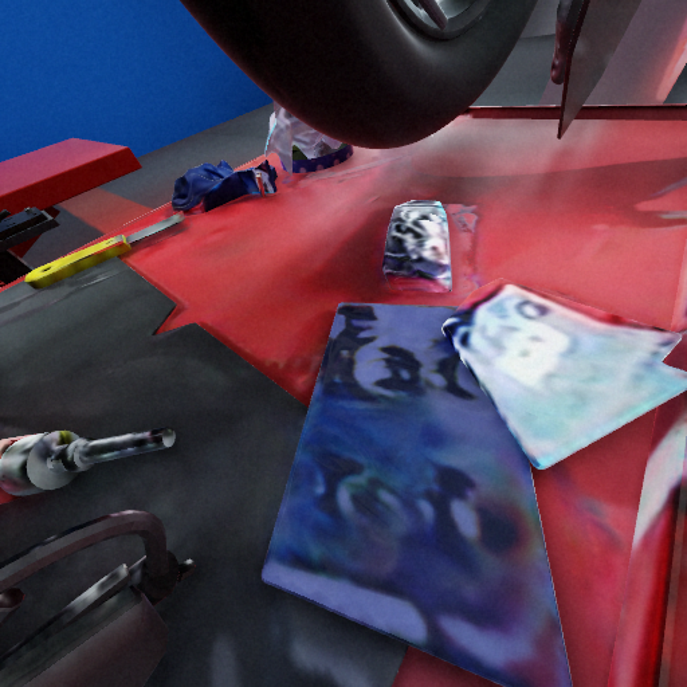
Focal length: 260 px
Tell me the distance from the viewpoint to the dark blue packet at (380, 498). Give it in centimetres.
The camera sees the dark blue packet at (380, 498) at a depth of 11.9 centimetres.
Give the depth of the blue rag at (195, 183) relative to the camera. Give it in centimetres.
The distance between the lens and the blue rag at (195, 183) is 36.7 centimetres.
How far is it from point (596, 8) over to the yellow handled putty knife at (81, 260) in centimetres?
Measured point to point, point (596, 8) and the yellow handled putty knife at (81, 260) are 54.4 centimetres apart.
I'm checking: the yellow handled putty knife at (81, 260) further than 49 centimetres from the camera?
no
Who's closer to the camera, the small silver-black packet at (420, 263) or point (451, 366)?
Out of the small silver-black packet at (420, 263) and point (451, 366), closest to the camera is point (451, 366).
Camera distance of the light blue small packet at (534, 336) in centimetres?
Measured from the camera, the light blue small packet at (534, 336) is 15.5 centimetres away.
